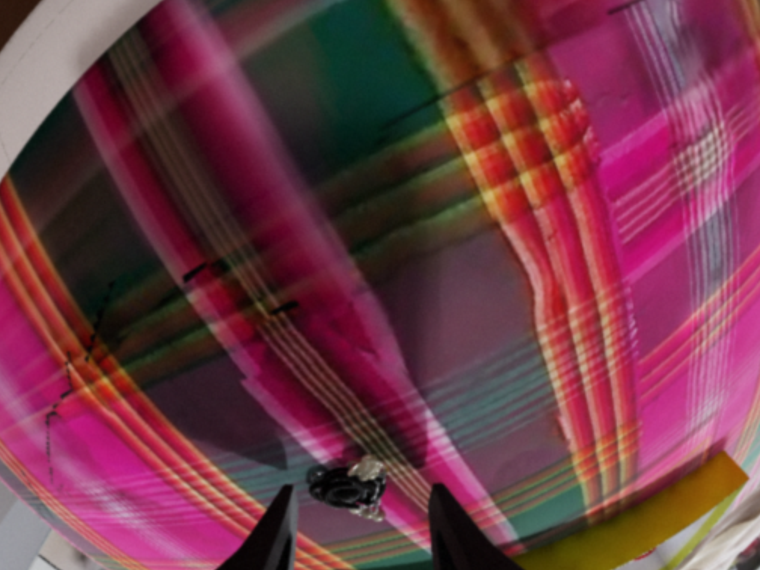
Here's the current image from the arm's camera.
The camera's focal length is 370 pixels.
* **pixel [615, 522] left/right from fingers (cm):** right by 15
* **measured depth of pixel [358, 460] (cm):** 10
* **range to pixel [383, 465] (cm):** 10
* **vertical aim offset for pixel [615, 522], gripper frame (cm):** down by 9
